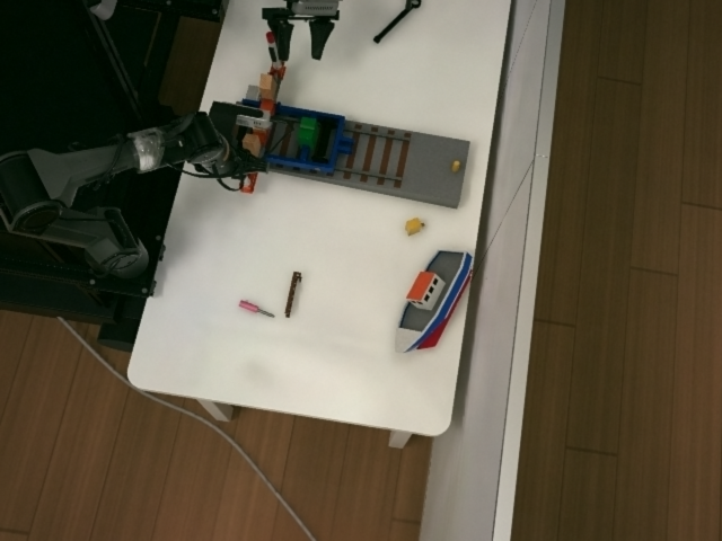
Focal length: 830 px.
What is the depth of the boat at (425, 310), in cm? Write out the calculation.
Physical size ~ 22.6 cm
Edges: (405, 352), (457, 250)
Size in the image = sqrt((457 - 405)**2 + (352 - 250)**2) = 114 px
Distance from the camera = focal length * physical size / size in the image = 830 * 22.6 / 114 = 164.5 cm
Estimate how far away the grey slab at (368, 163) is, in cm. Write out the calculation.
Physical size ~ 13.9 cm
Edges: (363, 190), (376, 125)
Size in the image = sqrt((376 - 363)**2 + (190 - 125)**2) = 66 px
Distance from the camera = focal length * physical size / size in the image = 830 * 13.9 / 66 = 174.8 cm
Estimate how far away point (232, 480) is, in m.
2.188
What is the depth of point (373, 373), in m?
1.561
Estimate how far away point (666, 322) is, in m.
2.459
